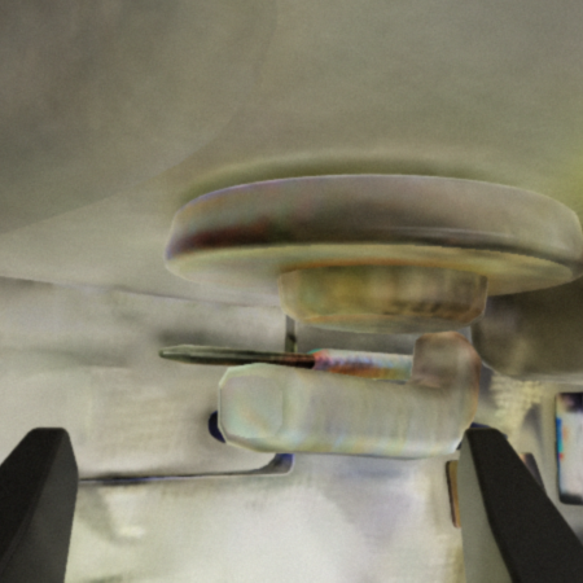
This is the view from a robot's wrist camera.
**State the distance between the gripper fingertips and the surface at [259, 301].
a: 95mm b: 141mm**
b

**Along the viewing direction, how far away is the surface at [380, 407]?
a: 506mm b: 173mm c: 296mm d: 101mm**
b

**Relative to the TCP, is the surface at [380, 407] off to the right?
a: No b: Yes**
b

